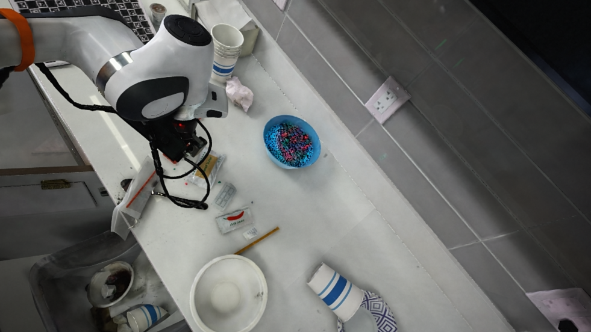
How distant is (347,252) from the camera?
77.9 cm

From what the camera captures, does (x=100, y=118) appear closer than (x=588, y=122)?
No

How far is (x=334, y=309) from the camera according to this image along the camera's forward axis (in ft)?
2.12

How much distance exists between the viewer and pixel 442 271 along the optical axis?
80.5 centimetres

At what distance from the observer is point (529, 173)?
563mm

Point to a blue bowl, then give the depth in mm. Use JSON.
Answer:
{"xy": [312, 133], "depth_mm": 852}

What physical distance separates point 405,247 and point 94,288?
105.6 cm

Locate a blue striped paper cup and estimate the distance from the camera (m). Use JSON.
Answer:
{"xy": [337, 296], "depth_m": 0.638}

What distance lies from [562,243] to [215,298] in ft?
2.35

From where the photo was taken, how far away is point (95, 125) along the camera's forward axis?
0.68 metres

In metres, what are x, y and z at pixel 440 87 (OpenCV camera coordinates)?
(0.309, -0.168, 0.614)

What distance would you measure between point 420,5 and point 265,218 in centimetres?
58.6

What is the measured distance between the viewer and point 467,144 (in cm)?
62.3

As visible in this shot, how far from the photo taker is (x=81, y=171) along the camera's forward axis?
2.164 feet

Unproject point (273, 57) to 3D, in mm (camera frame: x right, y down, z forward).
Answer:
(-73, -355, 928)

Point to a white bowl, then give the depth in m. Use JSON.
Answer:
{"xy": [240, 302], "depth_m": 0.619}

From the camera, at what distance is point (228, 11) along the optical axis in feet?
2.84

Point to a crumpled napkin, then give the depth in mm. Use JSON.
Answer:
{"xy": [237, 92], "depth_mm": 813}

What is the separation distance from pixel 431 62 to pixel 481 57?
0.09m

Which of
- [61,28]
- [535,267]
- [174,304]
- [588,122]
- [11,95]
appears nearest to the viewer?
[61,28]

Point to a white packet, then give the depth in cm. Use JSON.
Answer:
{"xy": [238, 219], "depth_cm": 69.8}

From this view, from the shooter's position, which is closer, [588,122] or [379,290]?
[588,122]
